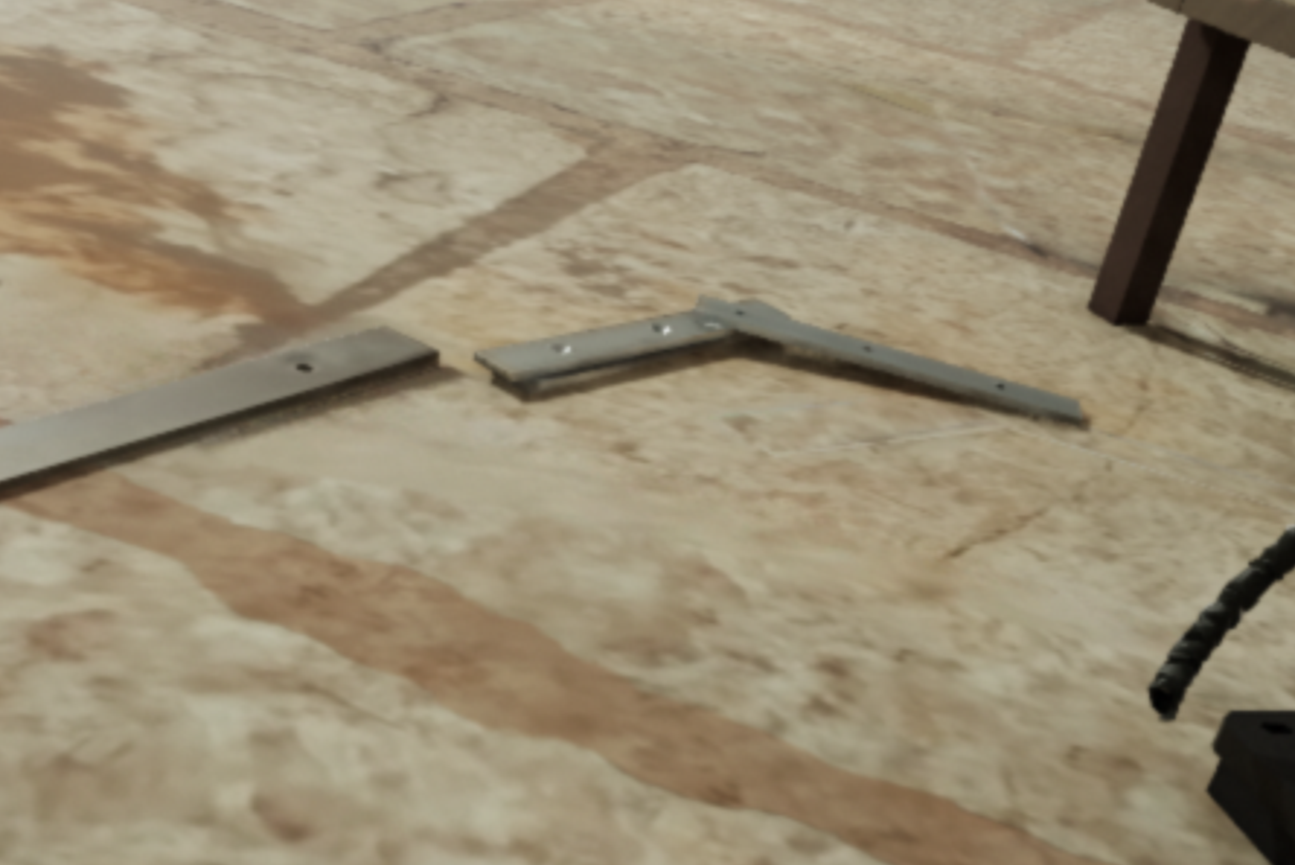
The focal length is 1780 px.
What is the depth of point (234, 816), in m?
0.46
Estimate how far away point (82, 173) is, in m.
0.87
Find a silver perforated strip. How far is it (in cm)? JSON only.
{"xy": [880, 362], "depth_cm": 80.8}
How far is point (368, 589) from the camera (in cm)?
57.1
